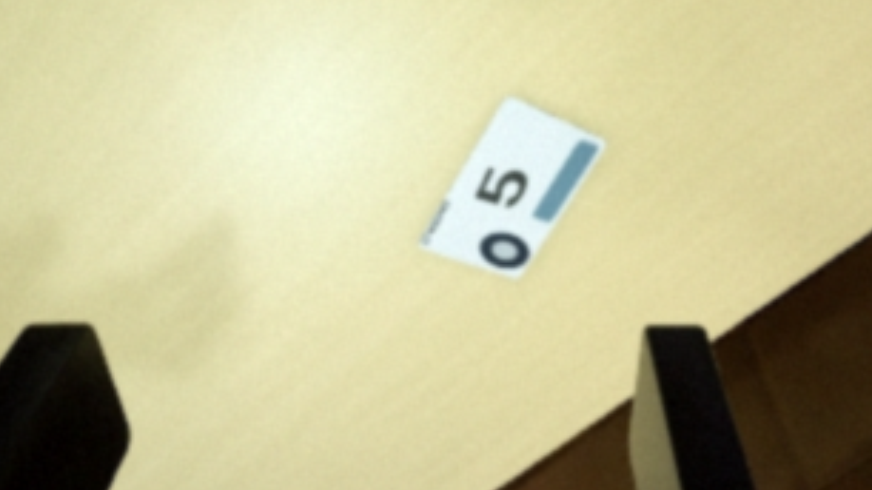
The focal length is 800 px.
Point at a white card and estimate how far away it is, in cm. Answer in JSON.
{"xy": [520, 209], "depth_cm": 35.6}
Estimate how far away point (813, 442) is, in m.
0.683
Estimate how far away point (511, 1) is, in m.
0.313
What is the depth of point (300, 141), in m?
0.343
